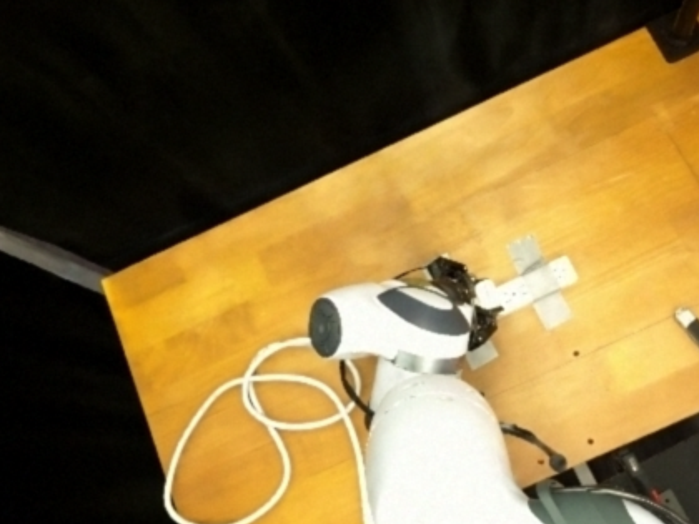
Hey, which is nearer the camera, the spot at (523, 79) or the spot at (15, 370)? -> spot at (15, 370)
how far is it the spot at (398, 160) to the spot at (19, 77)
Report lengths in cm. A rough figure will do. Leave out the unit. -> 61
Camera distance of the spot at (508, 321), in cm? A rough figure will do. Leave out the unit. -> 114
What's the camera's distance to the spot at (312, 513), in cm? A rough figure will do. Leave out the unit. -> 112
